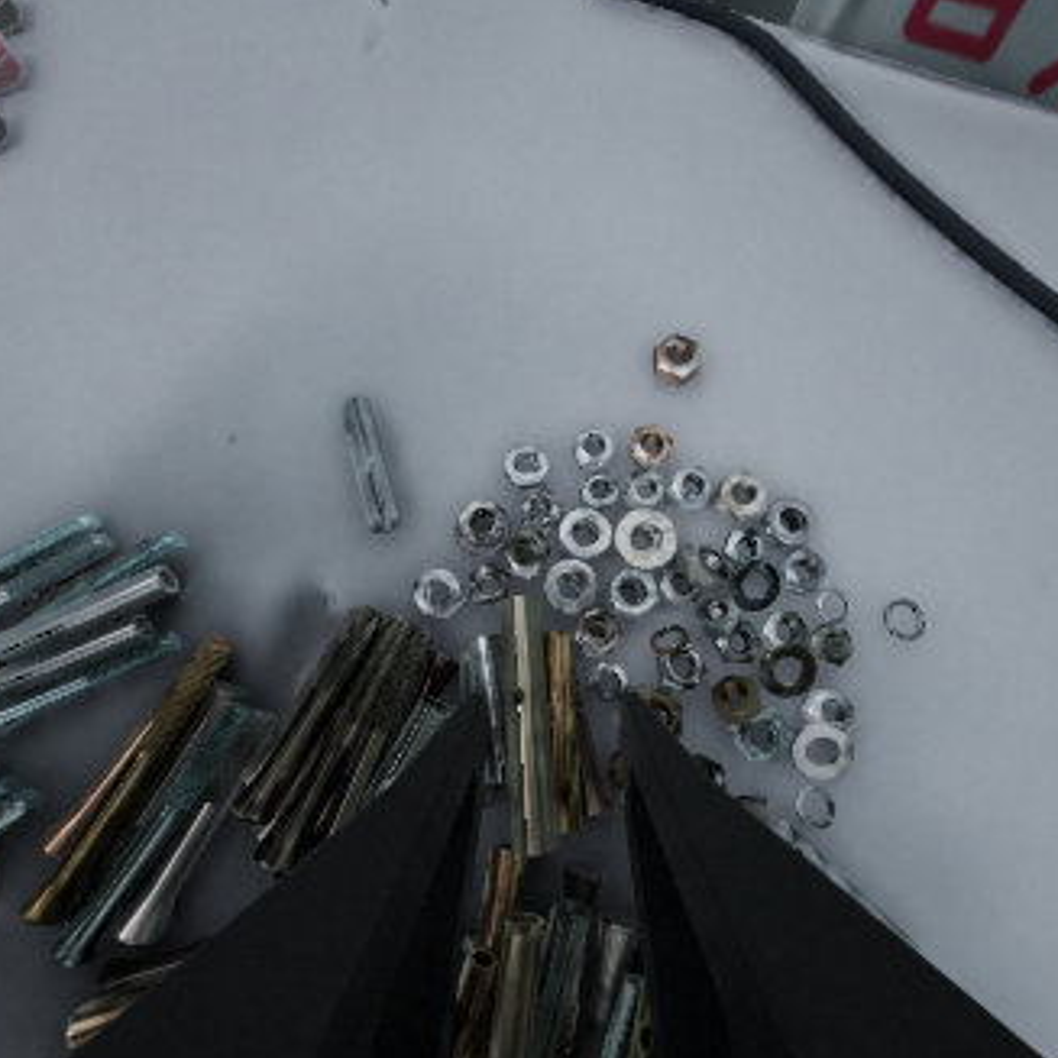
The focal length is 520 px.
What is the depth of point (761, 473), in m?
0.182
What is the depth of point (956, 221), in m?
0.207
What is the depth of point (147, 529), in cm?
17.0
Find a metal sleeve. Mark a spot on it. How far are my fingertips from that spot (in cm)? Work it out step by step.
Where the fingertips would meet: pixel (553, 717), depth ≈ 10.8 cm
Metal sleeve: pixel (535, 752), depth ≈ 13.2 cm
Ahead = object depth - fingertip depth = 13.2 - 10.8 = 2.4 cm
Right of the fingertips ≈ -0.6 cm
Down from the fingertips ≈ 1.7 cm
Distance = √(ahead² + right² + down²) = √(2.4² + (-0.6)² + 1.7²) = 3.0 cm
